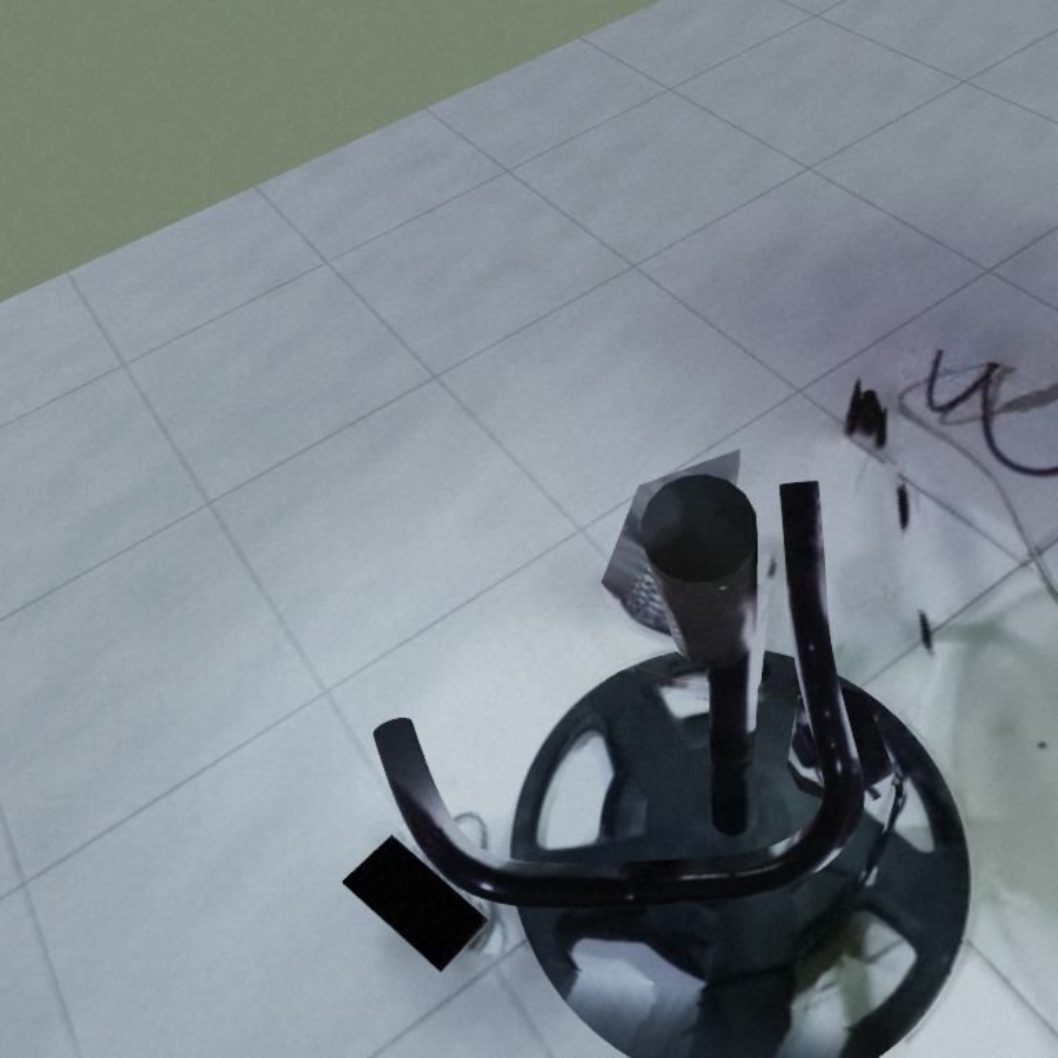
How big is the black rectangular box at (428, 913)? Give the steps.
True size ≈ 14.3 cm
Edge pixels: (367, 858), (464, 946)
Size in pixels = √((464 - 367)² + (946 - 858)²) = 131 px
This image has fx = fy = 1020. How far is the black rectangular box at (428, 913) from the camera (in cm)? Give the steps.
Distance = focal length · true size / size in pixels = 1020 · 14.3 / 131 = 111.3 cm
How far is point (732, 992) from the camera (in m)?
0.954
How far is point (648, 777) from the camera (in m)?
1.079
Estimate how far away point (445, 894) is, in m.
1.057
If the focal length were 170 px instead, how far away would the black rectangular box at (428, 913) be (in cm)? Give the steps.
Distance = focal length · true size / size in pixels = 170 · 14.3 / 131 = 18.6 cm
